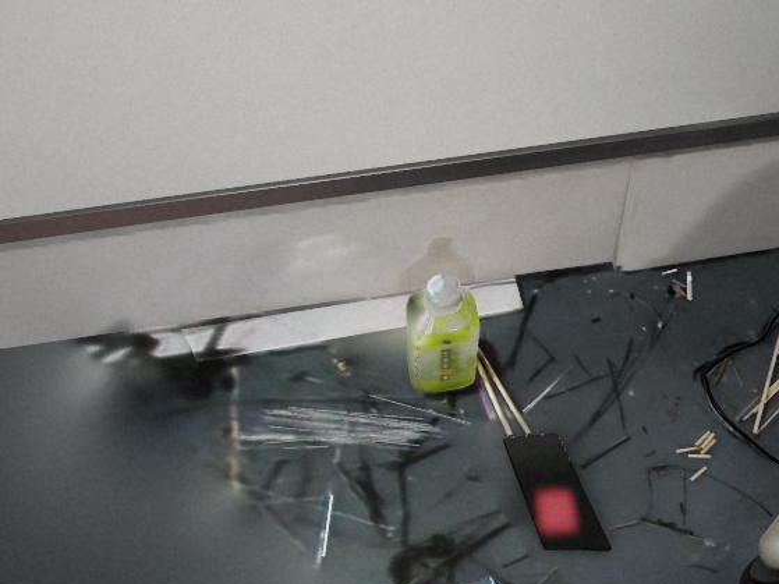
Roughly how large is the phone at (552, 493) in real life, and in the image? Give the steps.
True size ≈ 16.6 cm
Edge pixels: (526, 436), (578, 550)
Size in the image = √((578 − 526)² + (550 − 436)²) = 125 px
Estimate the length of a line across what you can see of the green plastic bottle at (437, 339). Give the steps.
True size ≈ 9.3 cm
Edge pixels: (407, 340), (479, 338)
Size in the image = √((479 − 407)² + (340 − 338)²) = 72 px
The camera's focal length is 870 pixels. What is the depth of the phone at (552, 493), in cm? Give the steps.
Depth = focal length × true size ÷ size in the image = 870 × 16.6 ÷ 125 = 115.5 cm
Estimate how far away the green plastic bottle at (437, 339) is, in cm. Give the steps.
Depth = focal length × true size ÷ size in the image = 870 × 9.3 ÷ 72 = 112.4 cm
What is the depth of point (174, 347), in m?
1.28
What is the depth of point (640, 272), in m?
1.31
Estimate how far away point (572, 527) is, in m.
1.10
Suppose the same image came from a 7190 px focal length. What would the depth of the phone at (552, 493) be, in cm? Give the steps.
Depth = focal length × true size ÷ size in the image = 7190 × 16.6 ÷ 125 = 954.8 cm
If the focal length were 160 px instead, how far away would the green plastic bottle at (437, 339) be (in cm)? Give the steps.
Depth = focal length × true size ÷ size in the image = 160 × 9.3 ÷ 72 = 20.7 cm
